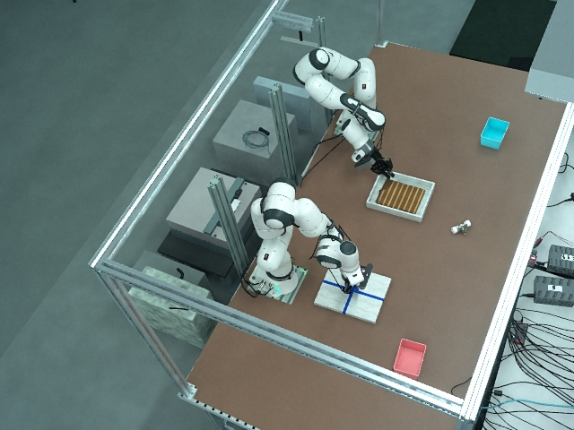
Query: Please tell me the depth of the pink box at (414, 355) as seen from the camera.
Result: 2.97 meters
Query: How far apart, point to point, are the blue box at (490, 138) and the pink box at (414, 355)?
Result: 1.30 meters
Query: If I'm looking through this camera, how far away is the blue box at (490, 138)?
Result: 3.59 meters
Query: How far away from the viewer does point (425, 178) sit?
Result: 3.49 meters
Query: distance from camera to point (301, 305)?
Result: 3.17 meters
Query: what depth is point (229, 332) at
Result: 3.13 meters
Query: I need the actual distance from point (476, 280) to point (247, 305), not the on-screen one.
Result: 1.07 meters
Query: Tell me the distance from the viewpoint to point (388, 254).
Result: 3.27 meters
